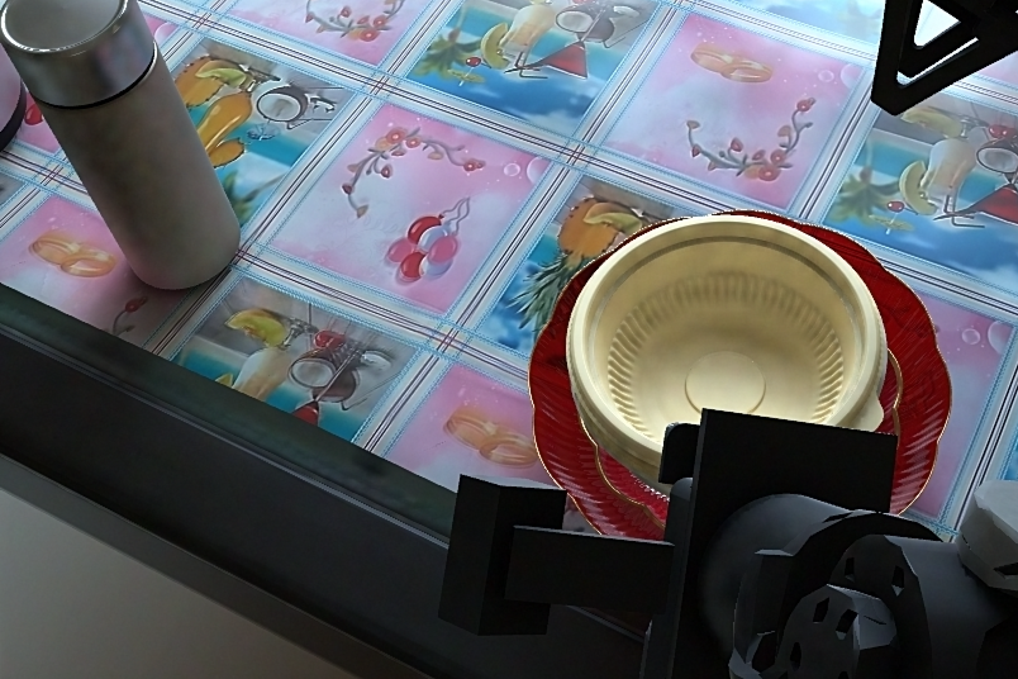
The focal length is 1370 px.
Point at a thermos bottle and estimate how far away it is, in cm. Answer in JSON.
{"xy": [141, 148], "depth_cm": 71.2}
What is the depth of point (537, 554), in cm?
39.0
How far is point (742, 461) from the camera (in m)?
0.42
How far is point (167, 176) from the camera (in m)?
0.74
